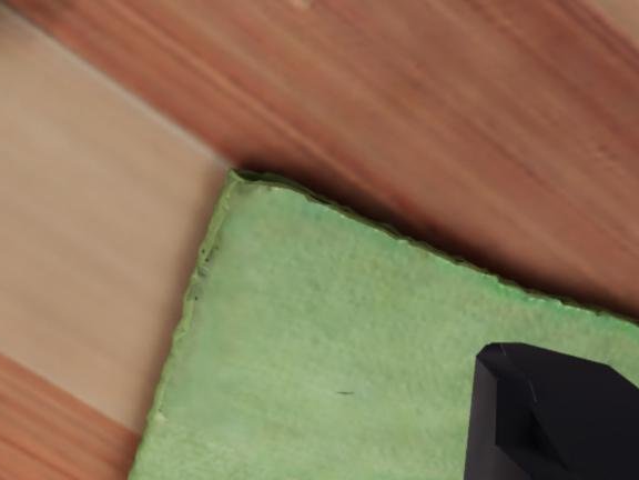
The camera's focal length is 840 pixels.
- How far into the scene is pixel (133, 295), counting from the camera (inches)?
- About 6.4 in.
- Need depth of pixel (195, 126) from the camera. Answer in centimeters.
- I'd say 15.1 cm.
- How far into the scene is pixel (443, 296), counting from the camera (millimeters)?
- Depth: 158 mm.
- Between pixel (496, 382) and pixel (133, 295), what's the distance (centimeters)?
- roughly 10.5 cm
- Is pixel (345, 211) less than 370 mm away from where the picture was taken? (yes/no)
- Yes.
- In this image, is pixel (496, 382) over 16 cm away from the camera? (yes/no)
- No.
